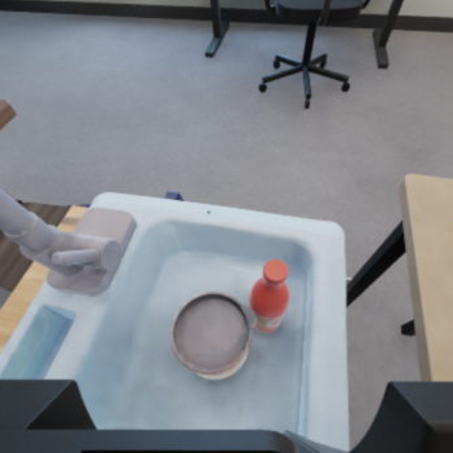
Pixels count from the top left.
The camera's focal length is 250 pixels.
Along the tool axis, the red bottle near x=272, y=303 sits beyond the tool tip by 67 mm.
In the end effector frame, the vertical misalignment between the approach axis and the gray faucet knob near x=58, y=260 is 90 mm up.
The end effector reaches the spot at x=337, y=372 with its fingertips after moving 74 mm to the right, 1 mm up and 50 mm forward.
From the fingertips, the distance to the spot at x=324, y=232 comes to 185 mm.
Compared with the fingertips, the gray faucet knob near x=58, y=260 sits off to the side by 105 mm to the left.
The horizontal offset in the image from the tool tip to the red bottle near x=272, y=303 is 27 mm to the right.
The gripper, to aim squarely at the red bottle near x=272, y=303, must move in the image up.
Looking through the camera, the gray faucet knob near x=58, y=260 is about 149 mm away.
